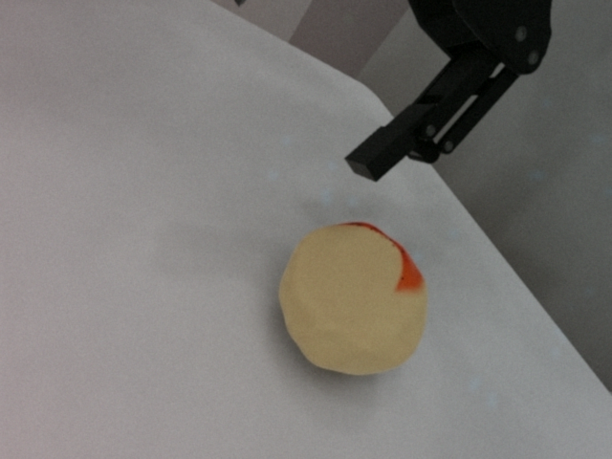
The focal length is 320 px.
In terms of distance to the camera, which is greater: the round pastry at column 327, row 281 or the point at column 498, row 164?
Comparing the round pastry at column 327, row 281 with the point at column 498, row 164, the object at greater depth is the point at column 498, row 164.

Estimate how far from the lens the point at column 129, row 431 is.
Measured from the camera, the point at column 129, row 431 is 0.084m away.

Using depth, how far is the round pastry at column 327, row 281 from the point at column 177, row 338?
The point at column 177, row 338 lies at a distance from the round pastry at column 327, row 281 of about 0.054m.

please estimate depth for the point at column 177, row 338
The distance between the lens and the point at column 177, row 338 is 0.105m.

For the point at column 272, row 427 and the point at column 355, row 214, which is farther from the camera?
Between the point at column 272, row 427 and the point at column 355, row 214, the more distant from the lens is the point at column 355, row 214.

camera to the point at column 382, row 161 distance pls
From the lens, the point at column 382, row 161 is about 0.109m away.

How far away does the point at column 130, row 347 sit from the point where this was shot?
The point at column 130, row 347 lies at roughly 0.096m from the camera.

